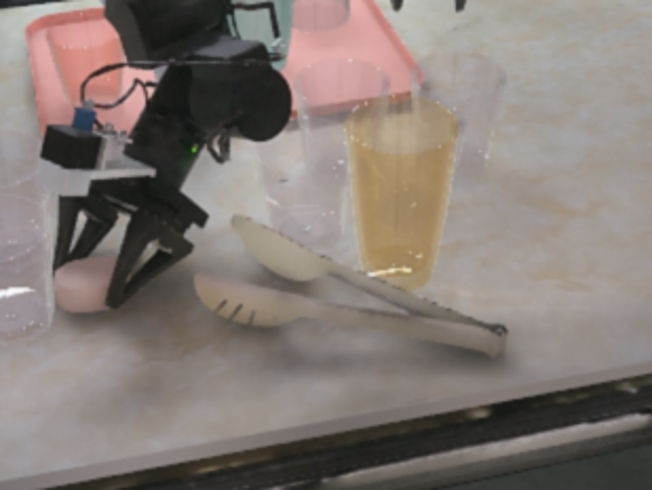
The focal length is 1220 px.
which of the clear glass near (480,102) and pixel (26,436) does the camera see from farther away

Farther: the clear glass near (480,102)

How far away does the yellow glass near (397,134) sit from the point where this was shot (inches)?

The camera is 37.6 inches from the yellow glass near (397,134).

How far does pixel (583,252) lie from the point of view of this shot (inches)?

39.7 inches.

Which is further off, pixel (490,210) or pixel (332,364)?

Pixel (490,210) is further.

